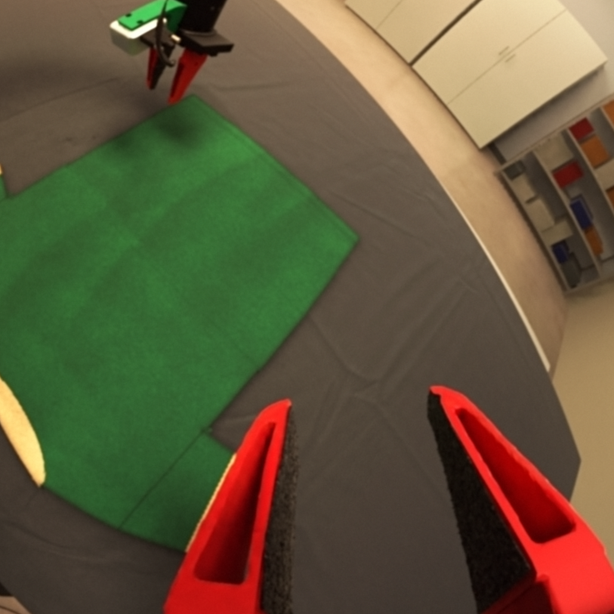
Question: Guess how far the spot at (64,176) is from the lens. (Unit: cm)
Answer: ~28.6 cm

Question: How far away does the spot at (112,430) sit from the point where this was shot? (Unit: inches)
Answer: ~9.8 in

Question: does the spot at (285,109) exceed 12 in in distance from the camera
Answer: yes

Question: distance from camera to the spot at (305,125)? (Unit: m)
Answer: ~0.487 m

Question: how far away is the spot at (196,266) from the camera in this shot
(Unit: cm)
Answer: ~33.4 cm

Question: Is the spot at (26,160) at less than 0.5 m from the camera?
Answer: yes

